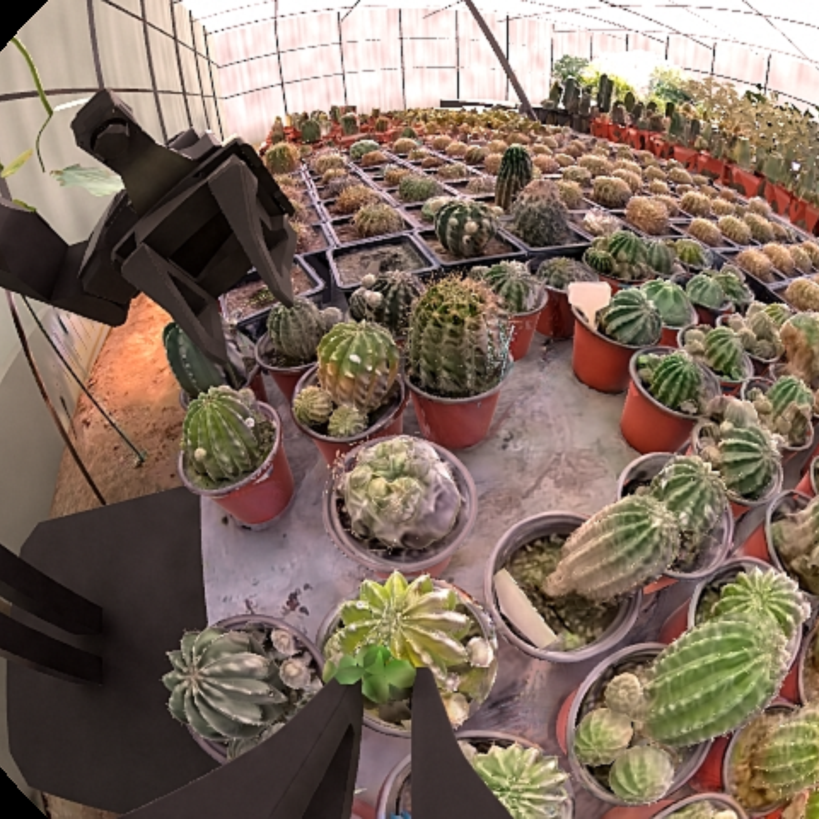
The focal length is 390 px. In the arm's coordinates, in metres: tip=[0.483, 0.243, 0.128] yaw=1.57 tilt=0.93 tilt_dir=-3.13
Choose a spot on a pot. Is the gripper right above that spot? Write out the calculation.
Pot: pixel (661, 729)
Going straight down, the gripper lands at: (422, 692)
Error right in the image ≈ 0.135 m
Error up in the image ≈ -0.042 m
Image right, in the arm's axes = (cos(yaw), sin(yaw)) = (cos(1.57), sin(1.57)) = (0.001, 1.000)
Image up, in the arm's axes = (-sin(yaw), cos(yaw)) = (-1.000, 0.001)
Move = error right × image right + error up × image up = 0.135 × (0.001, 1.000) + (-0.042) × (-1.000, 0.001) = (0.042, 0.135) m
Target = tip + move = (0.483, 0.243) + (0.042, 0.135) = (0.525, 0.378) m
Length of the move = √(0.042² + 0.135²) = 0.141 m
Lined up (within 0.02 m)? 0.141 ≥ 0.02, so no
